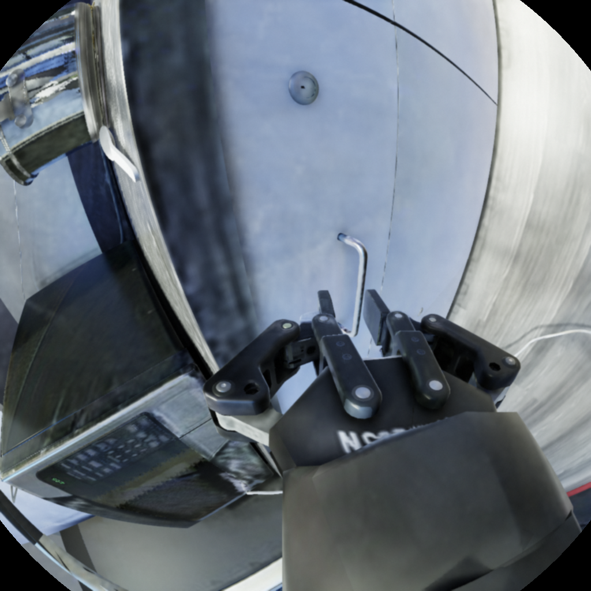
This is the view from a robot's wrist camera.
I want to know how far the spot at pixel 335,51 is from the camera.
1: 11.0cm 2: 7.0cm
=> 1
Please tell me whether the white spoon @ 105,142 or the cupboard door @ 445,168 is farther from the camera.
1: the white spoon 2: the cupboard door
=> 2
Estimate the camera's range to the spot at pixel 206,524.
1: 56.7cm 2: 118.6cm
=> 1
Let me know the depth of the spot at pixel 502,371.
1: 1.8cm 2: 7.7cm 3: 15.9cm 4: 3.8cm
=> 2
How far is it from the white spoon @ 105,142 over to the cupboard door @ 445,168?
1: 40.5cm 2: 90.8cm 3: 60.6cm
=> 1
What's the z-distance of the spot at pixel 542,425 from the camera?
1: 115.0cm 2: 202.8cm 3: 37.0cm 4: 65.2cm
=> 4
